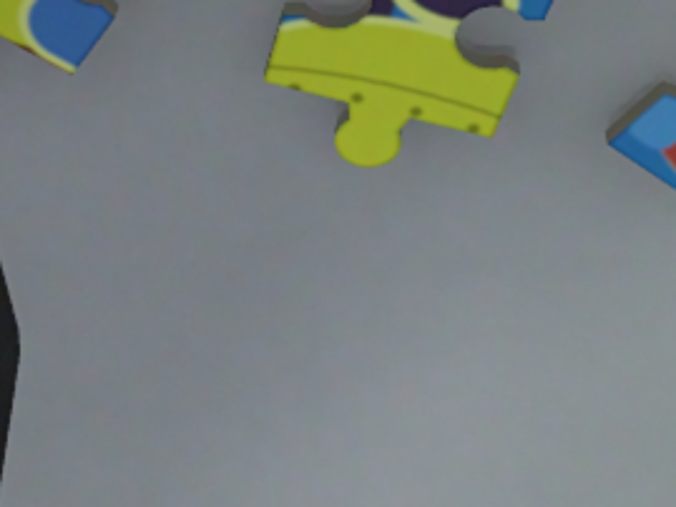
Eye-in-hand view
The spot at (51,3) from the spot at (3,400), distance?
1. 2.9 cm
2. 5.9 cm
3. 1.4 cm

2. 5.9 cm

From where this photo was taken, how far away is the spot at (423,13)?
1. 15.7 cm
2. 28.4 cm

1. 15.7 cm

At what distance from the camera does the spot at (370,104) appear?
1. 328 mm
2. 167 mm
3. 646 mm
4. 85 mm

2. 167 mm

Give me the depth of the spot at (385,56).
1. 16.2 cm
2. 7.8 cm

1. 16.2 cm

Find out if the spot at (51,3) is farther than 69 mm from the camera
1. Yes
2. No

1. Yes

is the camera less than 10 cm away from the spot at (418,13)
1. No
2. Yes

1. No

